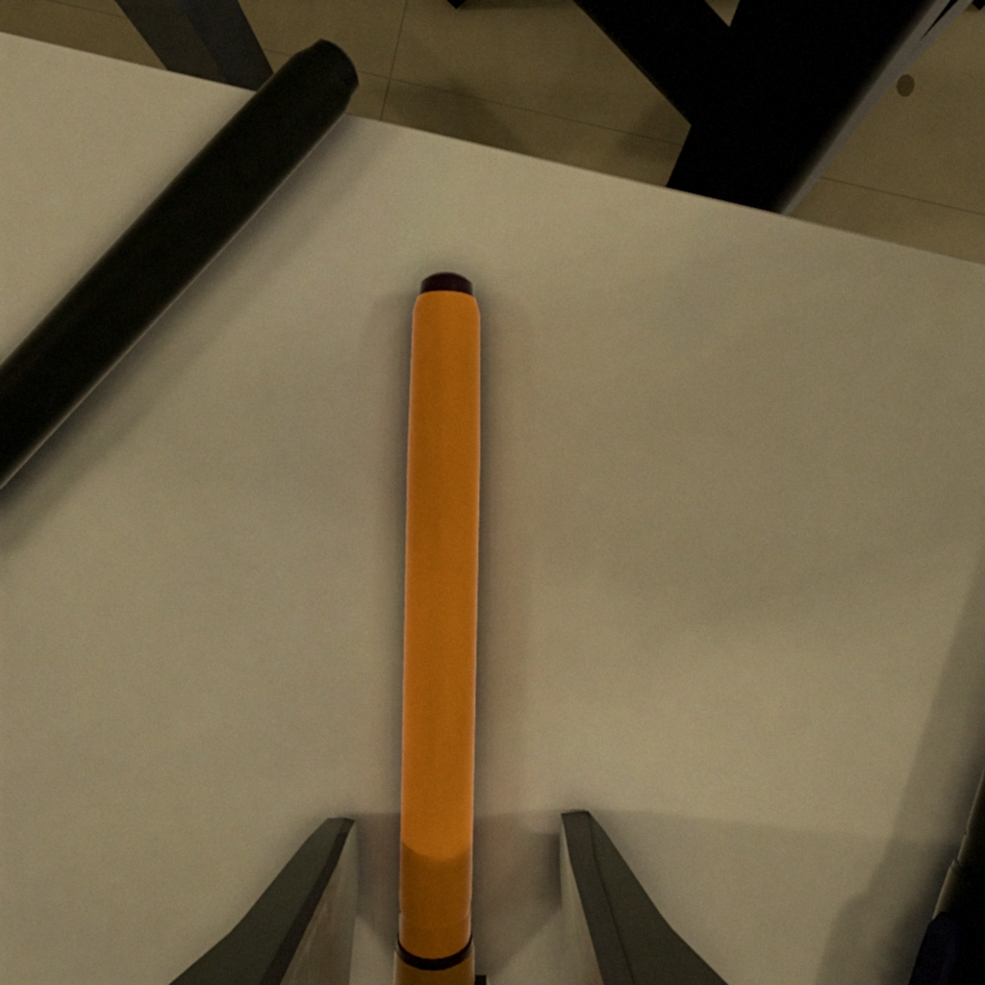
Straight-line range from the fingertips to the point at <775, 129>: 0.419 meters.
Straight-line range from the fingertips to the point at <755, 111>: 0.422 meters.
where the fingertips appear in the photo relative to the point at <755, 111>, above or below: Below.
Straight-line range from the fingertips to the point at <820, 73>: 0.397 meters.
